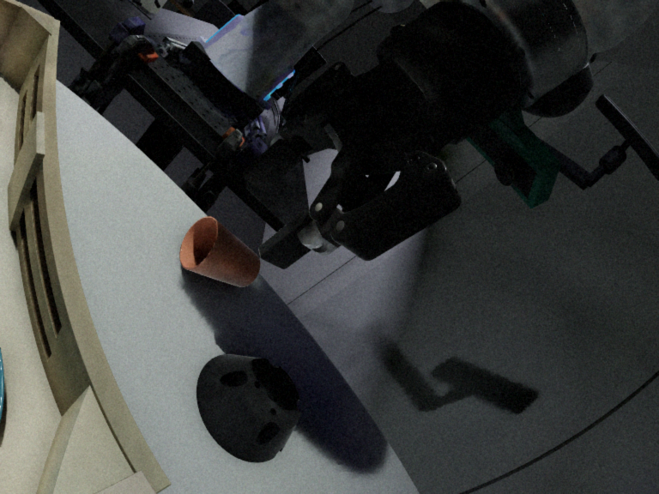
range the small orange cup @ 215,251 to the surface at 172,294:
40 mm
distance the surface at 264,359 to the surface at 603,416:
691 mm
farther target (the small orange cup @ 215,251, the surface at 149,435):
the small orange cup @ 215,251
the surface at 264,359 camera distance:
189 mm
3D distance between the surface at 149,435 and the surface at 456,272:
1094 mm
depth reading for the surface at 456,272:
1075 mm
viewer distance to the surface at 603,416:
422 mm
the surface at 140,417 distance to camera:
121 mm
